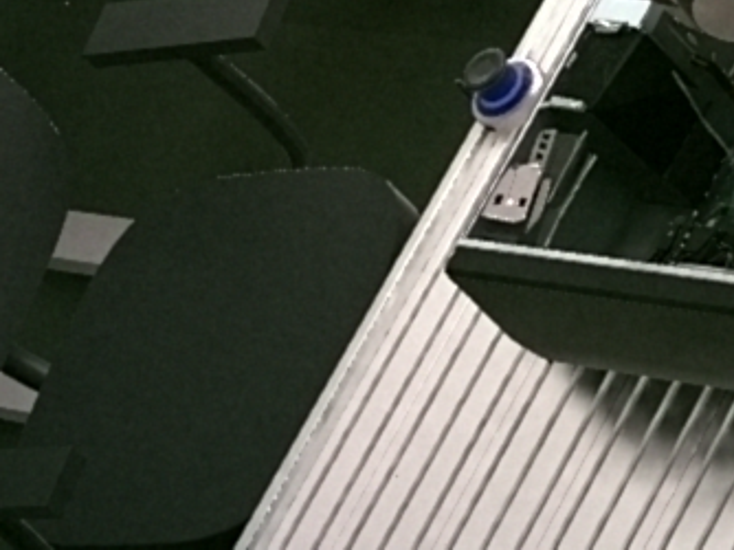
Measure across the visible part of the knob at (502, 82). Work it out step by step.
Real size ~ 7.5 cm
Endpoints: (479, 123), (517, 57)
Size in the image = sqrt((517 - 479)**2 + (123 - 57)**2) = 76 px
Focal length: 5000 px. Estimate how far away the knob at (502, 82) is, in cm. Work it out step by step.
Depth = focal length * real size / size in the image = 5000 * 7.5 / 76 = 493.4 cm
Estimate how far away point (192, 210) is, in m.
5.573
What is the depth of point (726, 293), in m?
4.130
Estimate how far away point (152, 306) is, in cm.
550.3
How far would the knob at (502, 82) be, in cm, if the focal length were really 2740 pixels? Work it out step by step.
Depth = focal length * real size / size in the image = 2740 * 7.5 / 76 = 270.4 cm
